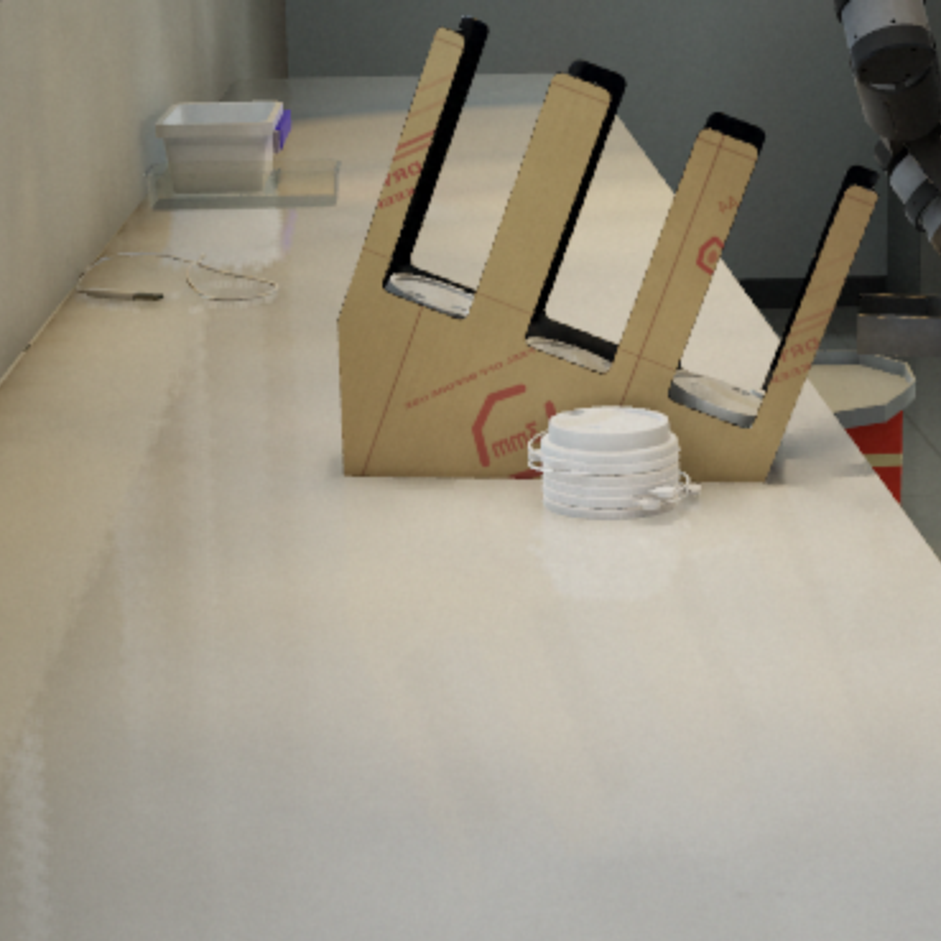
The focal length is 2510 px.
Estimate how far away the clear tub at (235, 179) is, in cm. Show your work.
Physical span: about 22.6 cm
Opposite edges: (148, 187), (338, 183)
Span in the image = sqrt((338 - 148)^2 + (187 - 183)^2) = 190 px
Distance = focal length * physical span / span in the image = 2510 * 22.6 / 190 = 298.6 cm
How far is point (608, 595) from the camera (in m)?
1.447
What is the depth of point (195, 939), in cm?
99.9
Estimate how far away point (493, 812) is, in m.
1.126
